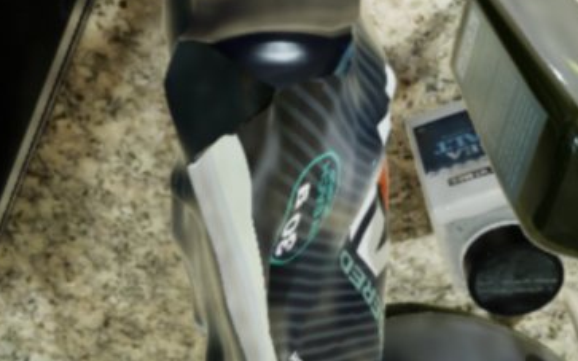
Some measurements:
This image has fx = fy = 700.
So how far away from us is the dark green glass bottle @ <574, 177> in this picture, in cm? Leave out the unit.
30.2
Estimate the distance from the camera to the surface at <526, 304>. Report lengths in cm. Leave out the unit.
41.4
Does the surface at <346, 288> appear closer to the camera than the surface at <206, 121> in this picture? (yes/no)
no
If you stretched a string from the surface at <346, 288> straight to the dark green glass bottle @ <574, 177>, how long would it be, in cm? Leave out the unit.
14.1
What's the camera depth reading for the surface at <346, 242>, in cm? Leave out the unit.
40.1
Report the point-to-point distance between the surface at <31, 350> and the surface at <346, 242>. Report lengths in cm. Leave out the unit.
41.6
Is the surface at <322, 225> or is the surface at <31, 350> the farther one from the camera?
surface at <31, 350>
